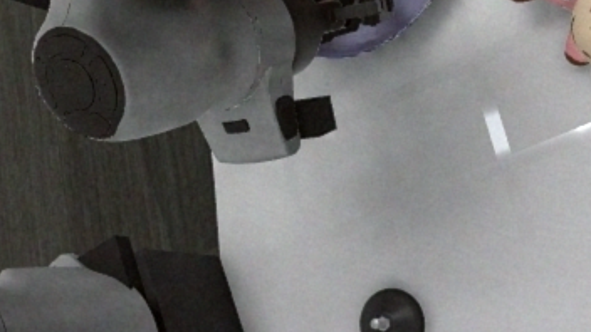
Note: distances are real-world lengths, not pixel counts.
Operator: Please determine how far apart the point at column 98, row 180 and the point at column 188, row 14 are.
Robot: Roughly 1407 mm
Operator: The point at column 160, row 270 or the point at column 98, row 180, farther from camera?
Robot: The point at column 98, row 180
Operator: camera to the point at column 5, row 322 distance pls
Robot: Roughly 779 mm
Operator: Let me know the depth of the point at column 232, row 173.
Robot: Roughly 1003 mm
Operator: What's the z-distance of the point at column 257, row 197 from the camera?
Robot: Roughly 985 mm
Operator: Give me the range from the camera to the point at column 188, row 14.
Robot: Roughly 686 mm
